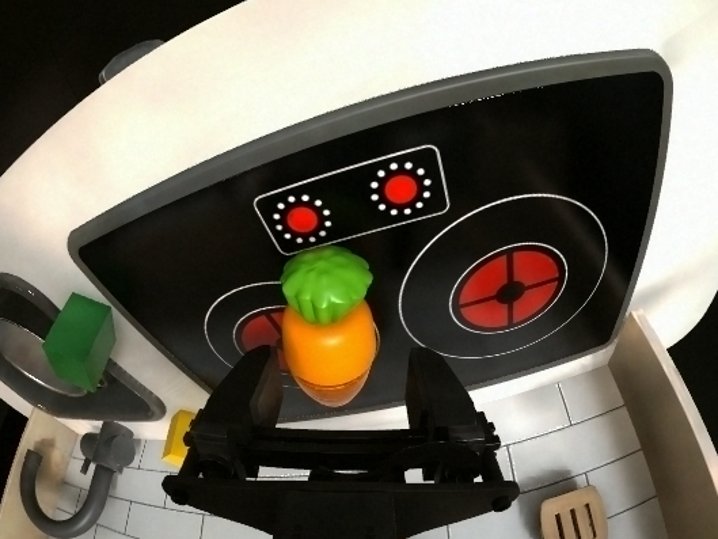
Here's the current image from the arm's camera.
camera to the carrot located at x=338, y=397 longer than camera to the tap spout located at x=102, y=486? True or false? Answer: False
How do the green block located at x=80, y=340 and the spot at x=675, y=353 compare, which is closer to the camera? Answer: The green block located at x=80, y=340
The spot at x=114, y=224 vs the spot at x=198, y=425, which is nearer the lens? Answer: The spot at x=198, y=425
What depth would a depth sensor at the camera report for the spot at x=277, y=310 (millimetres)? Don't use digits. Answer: One hundred sixty-one millimetres
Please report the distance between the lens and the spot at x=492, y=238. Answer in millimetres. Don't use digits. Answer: One hundred thirty-seven millimetres
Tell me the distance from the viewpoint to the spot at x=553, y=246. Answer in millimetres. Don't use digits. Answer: One hundred forty-one millimetres
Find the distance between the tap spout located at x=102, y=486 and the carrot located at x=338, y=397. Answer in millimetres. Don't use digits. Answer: Two hundred ninety-four millimetres
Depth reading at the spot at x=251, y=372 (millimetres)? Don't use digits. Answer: One hundred seventeen millimetres
